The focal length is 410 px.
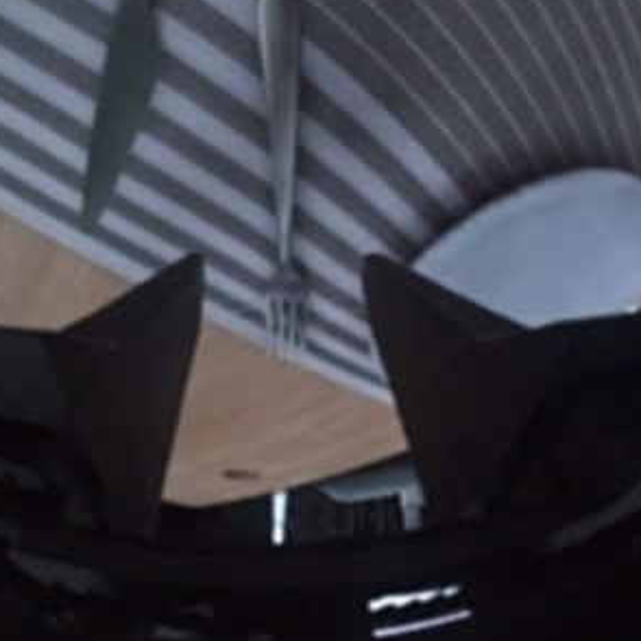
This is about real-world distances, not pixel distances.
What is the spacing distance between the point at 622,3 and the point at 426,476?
0.186 m

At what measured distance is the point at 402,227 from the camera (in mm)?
183

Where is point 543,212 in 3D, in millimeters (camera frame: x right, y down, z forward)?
(111, -48, 175)

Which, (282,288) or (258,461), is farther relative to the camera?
(258,461)

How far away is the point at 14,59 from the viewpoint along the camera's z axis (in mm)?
97

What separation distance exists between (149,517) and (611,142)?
0.228 m

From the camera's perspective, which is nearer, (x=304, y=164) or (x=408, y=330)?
(x=408, y=330)

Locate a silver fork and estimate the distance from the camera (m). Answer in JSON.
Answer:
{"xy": [280, 53], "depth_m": 0.111}

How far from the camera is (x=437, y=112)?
137 millimetres

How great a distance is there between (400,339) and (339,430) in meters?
0.301

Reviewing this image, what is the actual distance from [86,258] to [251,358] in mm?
124

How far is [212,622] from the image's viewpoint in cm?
4.6

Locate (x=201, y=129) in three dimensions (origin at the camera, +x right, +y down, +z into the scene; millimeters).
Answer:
(-44, -71, 135)

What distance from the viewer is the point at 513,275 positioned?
21.1cm

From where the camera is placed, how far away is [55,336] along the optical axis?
37mm

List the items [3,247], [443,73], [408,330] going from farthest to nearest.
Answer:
[3,247], [443,73], [408,330]

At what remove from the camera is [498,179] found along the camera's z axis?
0.540 feet

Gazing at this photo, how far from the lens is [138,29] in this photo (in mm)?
98
